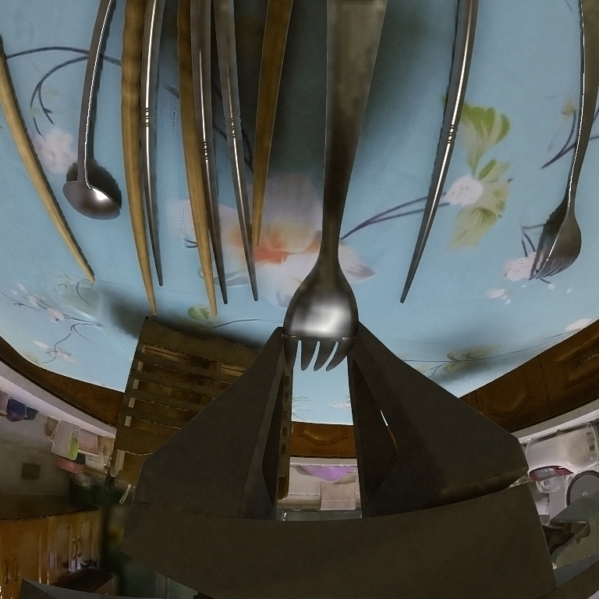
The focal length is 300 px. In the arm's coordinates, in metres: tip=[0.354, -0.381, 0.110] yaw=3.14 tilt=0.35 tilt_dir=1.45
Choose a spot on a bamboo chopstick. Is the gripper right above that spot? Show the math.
Bamboo chopstick: pixel (133, 47)
Spot straight below the gripper: (318, 218)
Error right in the picture ≈ -0.068 m
Error up in the picture ≈ 0.095 m
Picture right, in the arm's axes = (cos(yaw), sin(yaw)) = (cos(3.14), sin(3.14)) = (-1.000, 0.002)
Picture up, in the arm's axes = (-sin(yaw), cos(yaw)) = (-0.002, -1.000)
Move = error right × picture right + error up × picture up = -0.068 × (-1.000, 0.002) + 0.095 × (-0.002, -1.000) = (0.068, -0.095) m
Target = tip + move = (0.354, -0.381) + (0.068, -0.095) = (0.422, -0.476) m
Distance to move = √(0.068² + (-0.095)²) = 0.117 m
Lined up (within 0.02 m)? 0.117 ≥ 0.02, so no
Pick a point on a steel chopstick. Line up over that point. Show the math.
Steel chopstick: pixel (196, 15)
Spot straight below the gripper: (318, 218)
Error right in the picture ≈ -0.041 m
Error up in the picture ≈ 0.101 m
Picture right, in the arm's axes = (cos(yaw), sin(yaw)) = (cos(3.14), sin(3.14)) = (-1.000, 0.002)
Picture up, in the arm's axes = (-sin(yaw), cos(yaw)) = (-0.002, -1.000)
Move = error right × picture right + error up × picture up = -0.041 × (-1.000, 0.002) + 0.101 × (-0.002, -1.000) = (0.041, -0.101) m
Target = tip + move = (0.354, -0.381) + (0.041, -0.101) = (0.395, -0.482) m
Distance to move = √(0.041² + (-0.101)²) = 0.109 m
Lined up before the move (within 0.02 m)? 0.109 ≥ 0.02, so no
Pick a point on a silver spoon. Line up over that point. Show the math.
Silver spoon: pixel (89, 194)
Spot straight below the gripper: (318, 218)
Error right in the picture ≈ -0.112 m
Error up in the picture ≈ 0.033 m
Picture right, in the arm's axes = (cos(yaw), sin(yaw)) = (cos(3.14), sin(3.14)) = (-1.000, 0.002)
Picture up, in the arm's axes = (-sin(yaw), cos(yaw)) = (-0.002, -1.000)
Move = error right × picture right + error up × picture up = -0.112 × (-1.000, 0.002) + 0.033 × (-0.002, -1.000) = (0.112, -0.033) m
Target = tip + move = (0.354, -0.381) + (0.112, -0.033) = (0.466, -0.414) m
Distance to move = √(0.112² + (-0.033)²) = 0.117 m
Lined up before the move (within 0.02 m)? 0.117 ≥ 0.02, so no
